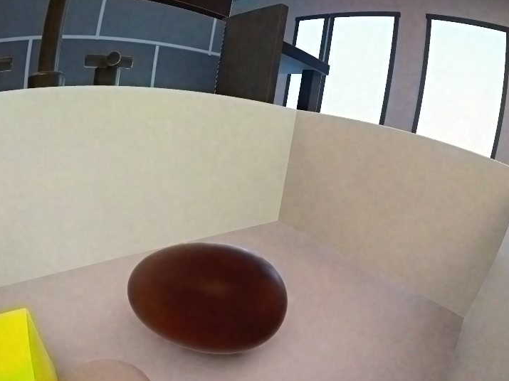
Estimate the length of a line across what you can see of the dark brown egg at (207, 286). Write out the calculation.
True span ≈ 3.6 cm
Endpoints: (207, 242), (207, 353)
Span in pixels = 353 - 242 = 111 px
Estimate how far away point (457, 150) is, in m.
0.118
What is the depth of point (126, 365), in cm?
7.9
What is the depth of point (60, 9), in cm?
9.5
